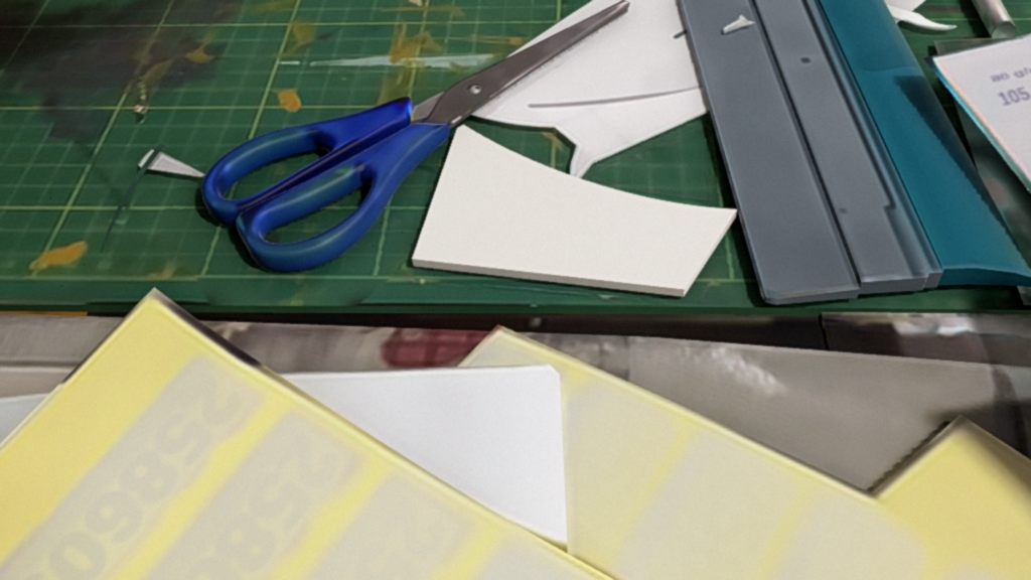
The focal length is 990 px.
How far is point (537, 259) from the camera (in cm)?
27.7
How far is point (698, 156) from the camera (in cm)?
31.0
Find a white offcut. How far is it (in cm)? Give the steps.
Pixel: (569, 235)
Opposite edges: (435, 194), (697, 275)
Size in pixels = sqrt((697 - 435)^2 + (275 - 194)^2) = 274 px
True size: about 8.1 cm
Distance from the camera = focal length * true size / size in pixels = 990 * 8.1 / 274 = 29.3 cm
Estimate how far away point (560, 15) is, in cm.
36.5
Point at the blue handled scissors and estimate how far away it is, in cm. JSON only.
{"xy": [382, 149], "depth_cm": 30.3}
